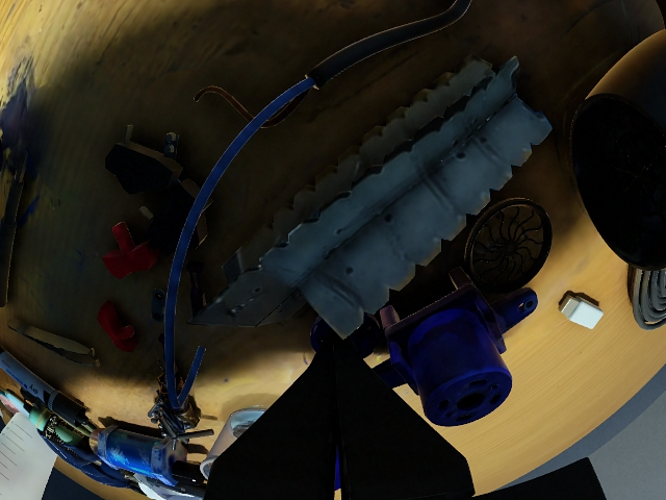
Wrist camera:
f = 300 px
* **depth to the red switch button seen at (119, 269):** 9.8 centimeters
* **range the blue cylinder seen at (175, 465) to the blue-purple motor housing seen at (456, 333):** 20.8 centimeters
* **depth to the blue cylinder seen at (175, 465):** 15.5 centimeters
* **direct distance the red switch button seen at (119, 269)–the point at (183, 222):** 4.0 centimeters
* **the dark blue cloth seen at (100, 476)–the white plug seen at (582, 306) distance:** 44.1 centimeters
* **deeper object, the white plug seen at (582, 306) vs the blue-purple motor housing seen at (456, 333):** The white plug
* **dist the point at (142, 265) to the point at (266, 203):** 5.4 centimeters
